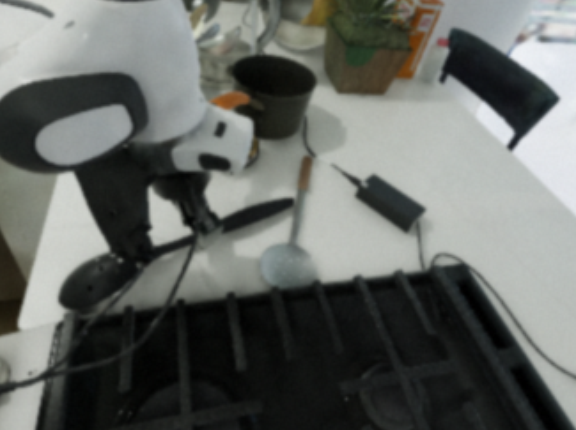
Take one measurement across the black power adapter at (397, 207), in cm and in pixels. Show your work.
True size ≈ 10.8 cm
Edges: (362, 182), (416, 221)
Size in pixels = √((416 − 362)² + (221 − 182)²) = 67 px
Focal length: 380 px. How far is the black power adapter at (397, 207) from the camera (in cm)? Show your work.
Depth = focal length × true size ÷ size in pixels = 380 × 10.8 ÷ 67 = 61.3 cm
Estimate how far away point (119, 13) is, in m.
0.268
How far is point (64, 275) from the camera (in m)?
0.503
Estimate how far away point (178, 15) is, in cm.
29.7
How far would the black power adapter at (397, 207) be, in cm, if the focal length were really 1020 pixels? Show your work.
Depth = focal length × true size ÷ size in pixels = 1020 × 10.8 ÷ 67 = 164.4 cm
